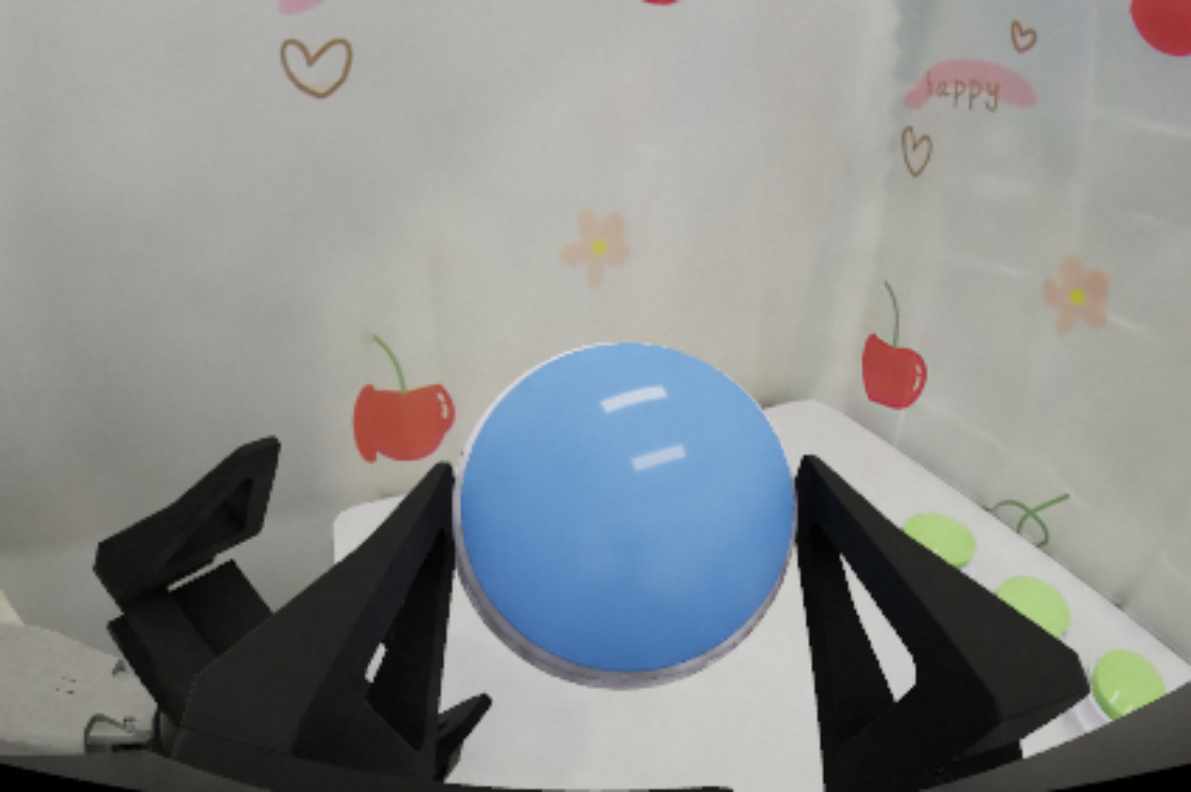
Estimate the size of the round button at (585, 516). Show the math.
Actual size: about 7.1 cm
Endpoints: (452, 516), (797, 516)
Apparent size = 797 - 452 = 345 px
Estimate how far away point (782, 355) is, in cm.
69.2
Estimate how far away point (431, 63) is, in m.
0.40
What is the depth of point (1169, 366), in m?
0.30
